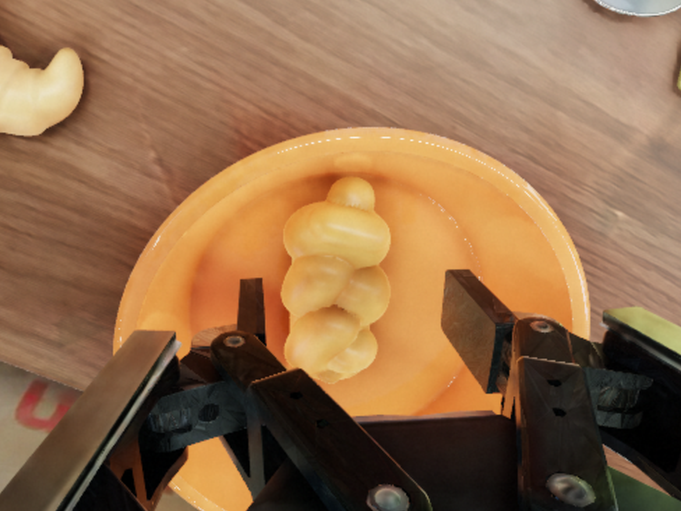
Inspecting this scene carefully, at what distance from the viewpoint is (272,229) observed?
0.656 feet

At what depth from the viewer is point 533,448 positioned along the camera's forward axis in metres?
0.084

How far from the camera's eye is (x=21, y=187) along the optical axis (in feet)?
0.590

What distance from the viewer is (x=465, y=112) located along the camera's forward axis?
199mm

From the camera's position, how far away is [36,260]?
0.622ft

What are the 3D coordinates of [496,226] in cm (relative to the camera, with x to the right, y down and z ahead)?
(5.5, -1.0, 19.7)

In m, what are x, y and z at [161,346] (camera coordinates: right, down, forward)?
(-0.039, 0.020, 0.109)

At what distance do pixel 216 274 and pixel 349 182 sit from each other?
63mm

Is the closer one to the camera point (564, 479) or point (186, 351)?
point (564, 479)

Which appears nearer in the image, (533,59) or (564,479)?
(564,479)

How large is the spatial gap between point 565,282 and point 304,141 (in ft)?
0.320

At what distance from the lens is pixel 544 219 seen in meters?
0.171

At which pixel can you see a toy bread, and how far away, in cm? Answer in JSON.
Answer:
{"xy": [346, 236], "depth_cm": 17.9}

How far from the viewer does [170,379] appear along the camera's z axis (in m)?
0.108

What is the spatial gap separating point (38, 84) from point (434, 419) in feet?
0.501

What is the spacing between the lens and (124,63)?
0.173m

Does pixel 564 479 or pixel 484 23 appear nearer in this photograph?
pixel 564 479

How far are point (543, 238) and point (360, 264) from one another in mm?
58
